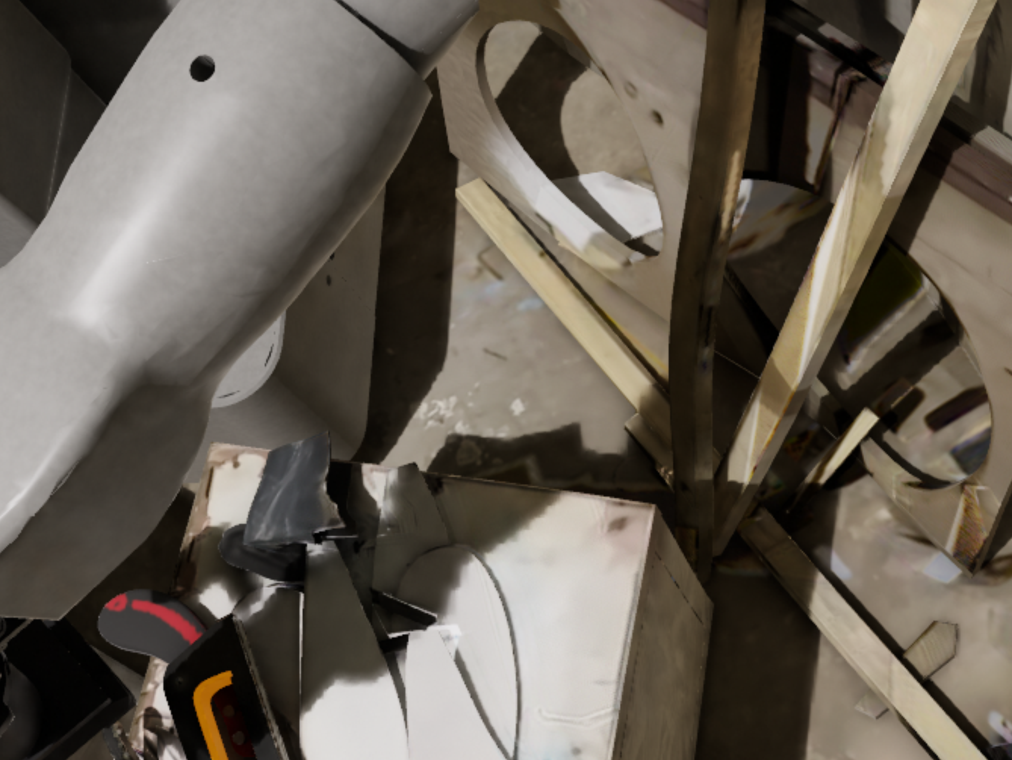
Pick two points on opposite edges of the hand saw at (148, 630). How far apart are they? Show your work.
Real size: about 4.1 cm
Edges: (138, 652), (167, 594)
Size in the image = sqrt((167 - 138)^2 + (652 - 594)^2) = 65 px
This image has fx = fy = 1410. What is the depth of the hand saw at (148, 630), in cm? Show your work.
Distance = focal length * real size / size in the image = 1410 * 4.1 / 65 = 88.9 cm
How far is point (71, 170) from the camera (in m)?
0.549
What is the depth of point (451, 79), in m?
1.242
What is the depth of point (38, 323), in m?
0.536
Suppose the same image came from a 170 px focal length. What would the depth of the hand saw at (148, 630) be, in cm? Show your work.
Distance = focal length * real size / size in the image = 170 * 4.1 / 65 = 10.7 cm
